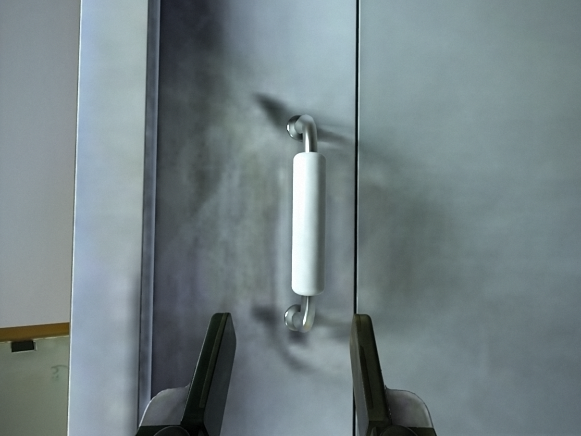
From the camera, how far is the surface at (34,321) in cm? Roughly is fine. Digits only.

25

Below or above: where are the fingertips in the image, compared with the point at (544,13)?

below

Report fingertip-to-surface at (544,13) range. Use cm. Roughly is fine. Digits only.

33

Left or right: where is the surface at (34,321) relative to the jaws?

left

